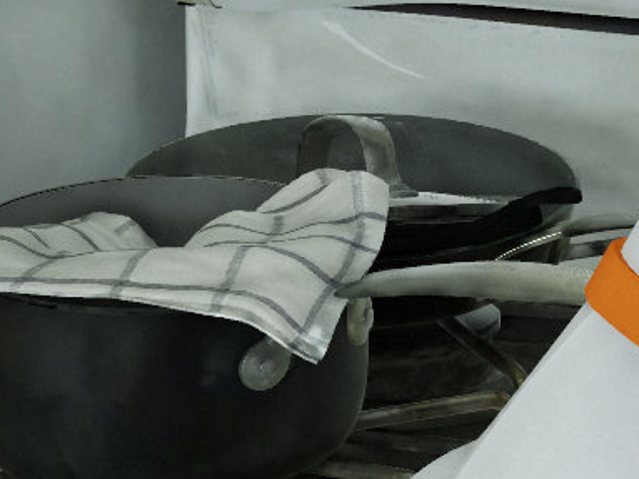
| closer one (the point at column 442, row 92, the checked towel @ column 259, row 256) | checked towel @ column 259, row 256 |
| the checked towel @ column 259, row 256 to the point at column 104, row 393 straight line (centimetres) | 8 |
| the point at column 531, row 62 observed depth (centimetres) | 197 |
